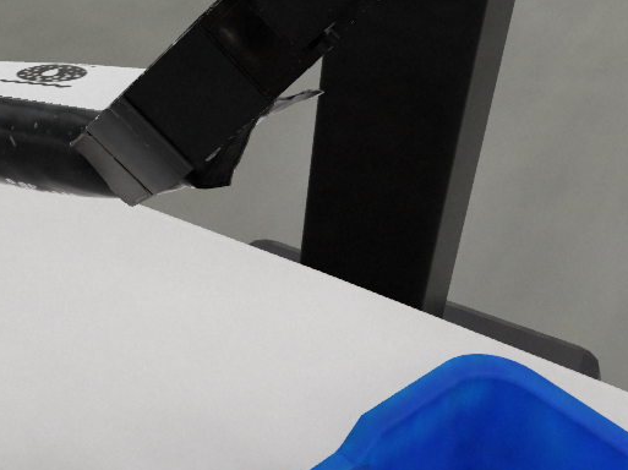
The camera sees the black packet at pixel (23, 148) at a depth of 260 mm.
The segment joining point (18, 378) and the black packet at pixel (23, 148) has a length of 202 mm.
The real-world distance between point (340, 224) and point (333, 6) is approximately 759 mm.
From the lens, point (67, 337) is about 457 mm away.
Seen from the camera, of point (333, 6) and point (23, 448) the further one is point (23, 448).
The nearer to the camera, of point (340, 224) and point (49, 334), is point (49, 334).
